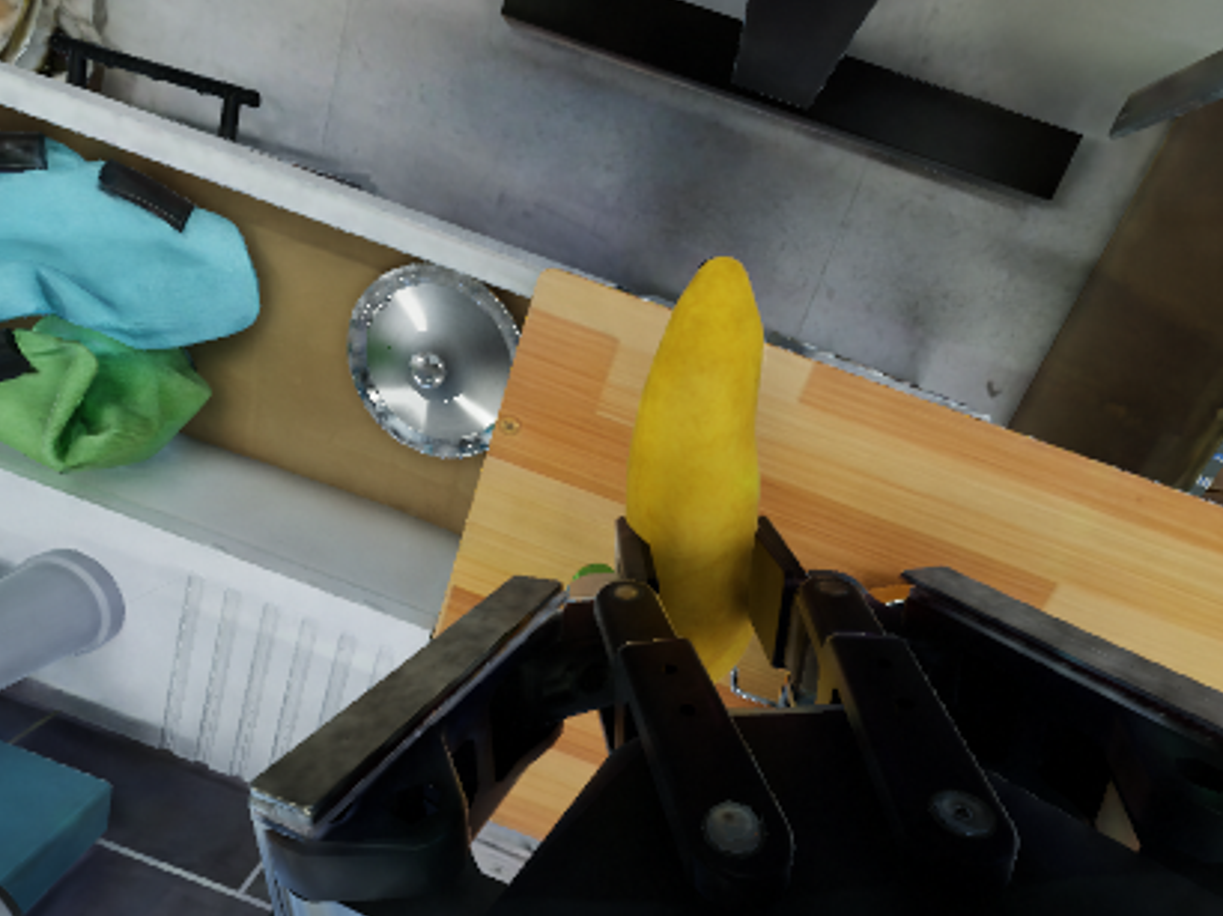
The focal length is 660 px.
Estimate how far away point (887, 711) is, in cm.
8.8
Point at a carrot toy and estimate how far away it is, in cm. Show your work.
Location: (678, 487)
Opposite edges: (626, 467), (757, 470)
Size in the image = √((757 − 626)² + (470 − 467)²) = 131 px
True size ≈ 2.9 cm
Depth = focal length × true size / size in the image = 660 × 2.9 / 131 = 14.6 cm
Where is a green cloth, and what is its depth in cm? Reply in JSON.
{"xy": [61, 419], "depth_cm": 28.2}
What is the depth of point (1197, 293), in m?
0.514
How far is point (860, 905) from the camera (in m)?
0.069
